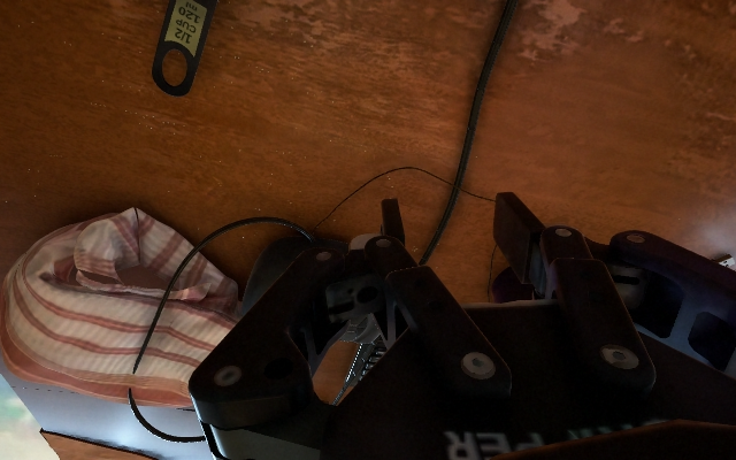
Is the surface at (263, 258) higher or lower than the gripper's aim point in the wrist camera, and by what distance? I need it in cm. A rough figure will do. down 10 centimeters
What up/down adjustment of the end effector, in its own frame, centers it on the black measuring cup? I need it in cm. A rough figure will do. up 7 centimeters
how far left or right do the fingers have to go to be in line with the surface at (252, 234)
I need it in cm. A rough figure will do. left 13 centimeters
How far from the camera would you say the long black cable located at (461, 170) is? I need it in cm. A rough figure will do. 30 centimeters
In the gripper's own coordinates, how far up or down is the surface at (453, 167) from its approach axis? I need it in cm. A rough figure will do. down 2 centimeters
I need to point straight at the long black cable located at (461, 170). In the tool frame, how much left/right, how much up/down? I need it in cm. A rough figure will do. right 4 centimeters, down 2 centimeters
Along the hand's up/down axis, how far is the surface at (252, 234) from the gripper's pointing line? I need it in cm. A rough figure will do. down 9 centimeters
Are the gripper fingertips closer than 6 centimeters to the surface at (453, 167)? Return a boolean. false
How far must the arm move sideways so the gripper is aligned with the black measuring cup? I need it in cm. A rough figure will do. left 12 centimeters
